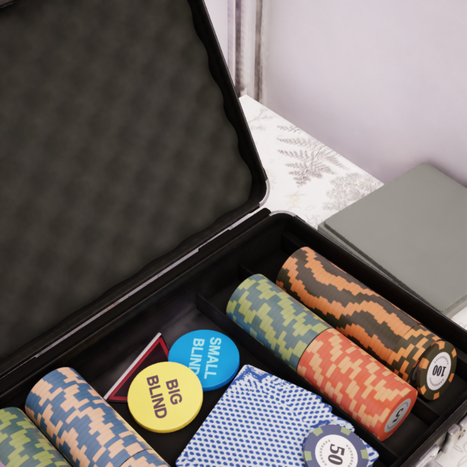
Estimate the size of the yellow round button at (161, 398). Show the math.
Real size ≈ 4.9 cm
Edge pixels: (129, 409), (201, 385)
Size in the image = √((201 − 129)² + (409 − 385)²) = 76 px
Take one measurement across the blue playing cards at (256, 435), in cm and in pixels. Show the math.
Real size ≈ 5.7 cm
Edge pixels: (212, 410), (289, 455)
Size in the image = √((289 − 212)² + (455 − 410)²) = 89 px
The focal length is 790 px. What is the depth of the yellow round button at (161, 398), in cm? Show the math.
Depth = focal length × real size / size in the image = 790 × 4.9 / 76 = 50.9 cm
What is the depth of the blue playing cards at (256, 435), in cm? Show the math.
Depth = focal length × real size / size in the image = 790 × 5.7 / 89 = 50.6 cm
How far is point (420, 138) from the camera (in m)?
0.684
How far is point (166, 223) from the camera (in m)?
0.575
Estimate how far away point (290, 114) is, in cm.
80.8
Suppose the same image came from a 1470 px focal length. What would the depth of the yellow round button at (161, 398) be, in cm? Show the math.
Depth = focal length × real size / size in the image = 1470 × 4.9 / 76 = 94.8 cm
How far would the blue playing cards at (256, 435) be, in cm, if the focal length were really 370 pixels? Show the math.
Depth = focal length × real size / size in the image = 370 × 5.7 / 89 = 23.7 cm
